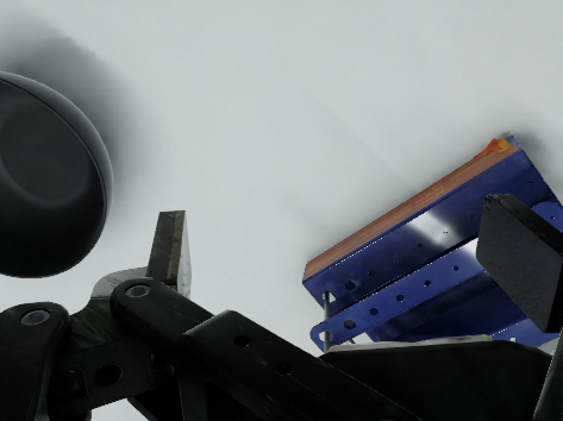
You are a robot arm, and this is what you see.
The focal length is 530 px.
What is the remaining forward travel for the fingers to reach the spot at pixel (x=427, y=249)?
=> 18.9 cm
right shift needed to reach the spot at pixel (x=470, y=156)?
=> yes
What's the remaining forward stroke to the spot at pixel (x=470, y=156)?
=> 21.3 cm
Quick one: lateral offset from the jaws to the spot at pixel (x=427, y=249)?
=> right 12.2 cm
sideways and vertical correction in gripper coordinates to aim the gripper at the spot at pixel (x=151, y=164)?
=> left 8.7 cm / down 8.5 cm
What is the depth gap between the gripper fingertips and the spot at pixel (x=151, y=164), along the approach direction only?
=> 28.4 cm
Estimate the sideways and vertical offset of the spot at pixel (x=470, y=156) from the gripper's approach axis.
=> right 15.5 cm / down 6.0 cm
